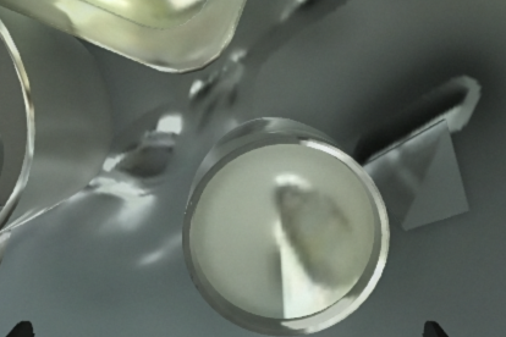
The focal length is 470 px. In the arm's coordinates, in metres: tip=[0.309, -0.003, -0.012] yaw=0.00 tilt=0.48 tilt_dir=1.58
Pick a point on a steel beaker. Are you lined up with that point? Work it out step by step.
Steel beaker: at (289, 216)
Where the gripper would land: (237, 231)
Offset right in the image ≈ 0.022 m
Offset up in the image ≈ 0.006 m
Image right, in the arm's axes = (cos(yaw), sin(yaw)) = (cos(0.00), sin(0.00)) = (1.000, 0.000)
Image up, in the arm's axes = (-sin(yaw), cos(yaw)) = (0.000, 1.000)
Move = offset right · image right + offset up · image up = 0.022 · (1.000, 0.000) + 0.006 · (0.000, 1.000) = (0.022, 0.006) m
Goal = tip + move = (0.309, -0.003) + (0.022, 0.006) = (0.331, 0.003) m
Length of the move = √(0.022² + 0.006²) = 0.023 m
Lined up (within 0.02 m)? 0.023 ≥ 0.02, so no
